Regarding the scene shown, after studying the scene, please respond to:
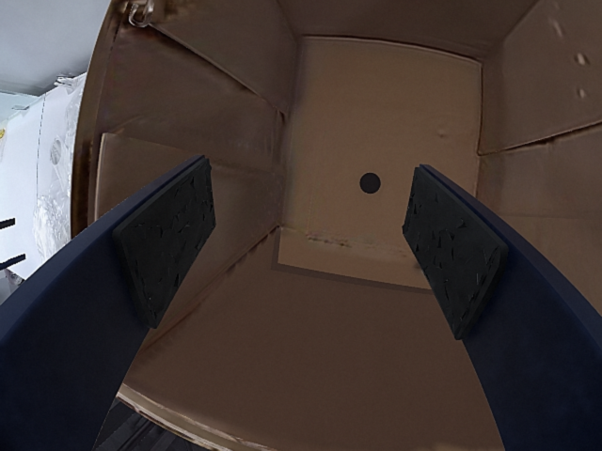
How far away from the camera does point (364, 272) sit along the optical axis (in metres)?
0.376

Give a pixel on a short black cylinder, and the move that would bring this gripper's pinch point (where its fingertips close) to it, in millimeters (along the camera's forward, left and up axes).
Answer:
(370, 182), offset (260, -87, 46)

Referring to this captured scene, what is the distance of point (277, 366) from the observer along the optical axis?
0.584 ft

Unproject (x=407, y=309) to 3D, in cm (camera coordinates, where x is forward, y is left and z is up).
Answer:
(30.4, -12.7, -10.0)

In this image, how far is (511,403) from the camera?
0.031m

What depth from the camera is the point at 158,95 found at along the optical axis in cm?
14.5

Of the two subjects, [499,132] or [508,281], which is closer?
[508,281]

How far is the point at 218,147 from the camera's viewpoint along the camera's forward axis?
235mm

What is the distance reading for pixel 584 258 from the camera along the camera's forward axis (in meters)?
0.112

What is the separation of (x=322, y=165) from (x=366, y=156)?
6.1cm

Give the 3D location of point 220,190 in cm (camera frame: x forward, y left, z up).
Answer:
(22.9, 6.9, 3.0)

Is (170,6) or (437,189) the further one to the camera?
(170,6)

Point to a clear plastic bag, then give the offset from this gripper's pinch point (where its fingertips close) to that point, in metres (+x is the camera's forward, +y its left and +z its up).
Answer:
(59, 164), offset (0.386, 0.581, 0.135)

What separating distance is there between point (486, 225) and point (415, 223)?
0.116ft

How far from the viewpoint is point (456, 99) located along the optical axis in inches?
12.57

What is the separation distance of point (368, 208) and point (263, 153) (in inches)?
6.13

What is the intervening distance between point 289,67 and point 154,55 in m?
0.258

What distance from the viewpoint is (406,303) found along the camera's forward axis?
12.67 inches

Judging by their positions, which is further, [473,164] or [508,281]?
[473,164]
